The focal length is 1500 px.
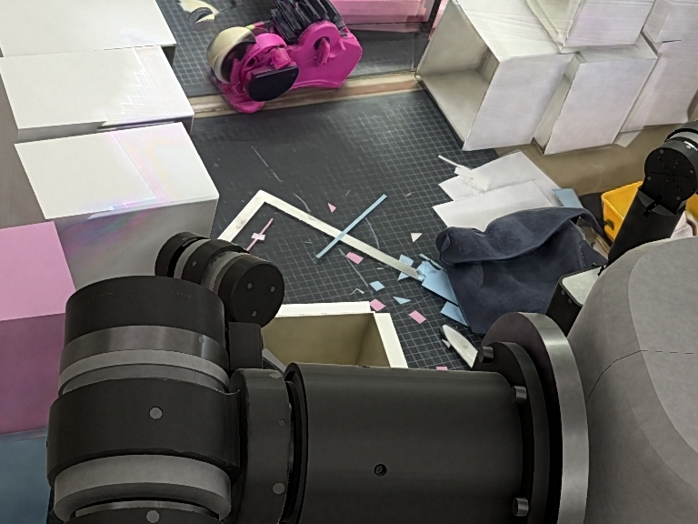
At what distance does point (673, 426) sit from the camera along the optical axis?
79.6 cm

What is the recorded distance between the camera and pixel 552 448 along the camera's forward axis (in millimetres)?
823

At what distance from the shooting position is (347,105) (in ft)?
6.49

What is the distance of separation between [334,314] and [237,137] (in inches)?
15.22

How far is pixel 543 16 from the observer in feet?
6.32

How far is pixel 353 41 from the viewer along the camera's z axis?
193.5 centimetres

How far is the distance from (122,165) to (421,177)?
637 millimetres

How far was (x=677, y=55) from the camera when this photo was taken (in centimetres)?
198.7

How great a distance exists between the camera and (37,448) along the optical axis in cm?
133.4

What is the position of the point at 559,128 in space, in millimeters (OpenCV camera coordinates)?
(275, -174, 1965)

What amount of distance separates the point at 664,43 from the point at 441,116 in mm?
305

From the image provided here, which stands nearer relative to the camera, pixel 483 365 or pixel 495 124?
pixel 483 365

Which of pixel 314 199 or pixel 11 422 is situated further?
pixel 314 199

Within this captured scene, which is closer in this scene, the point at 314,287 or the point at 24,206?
the point at 24,206

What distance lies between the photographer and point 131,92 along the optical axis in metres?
1.42

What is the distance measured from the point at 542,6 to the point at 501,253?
36.6 cm

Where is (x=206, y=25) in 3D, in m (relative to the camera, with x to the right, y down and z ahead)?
(-0.186, -0.309, 1.948)
